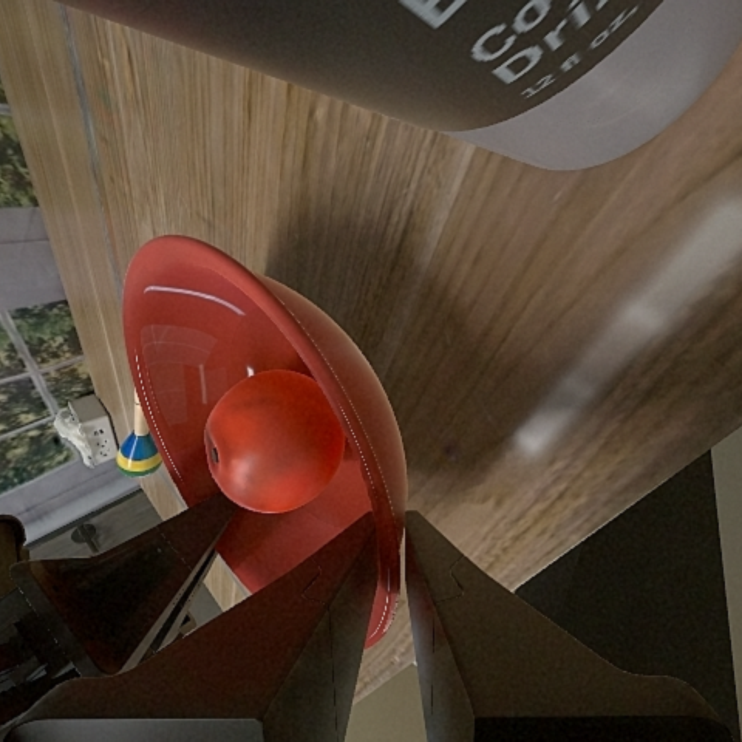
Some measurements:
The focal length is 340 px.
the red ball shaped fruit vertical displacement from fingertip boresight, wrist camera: 1.1in up
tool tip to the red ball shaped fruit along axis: 0.8in
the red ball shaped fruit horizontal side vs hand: left
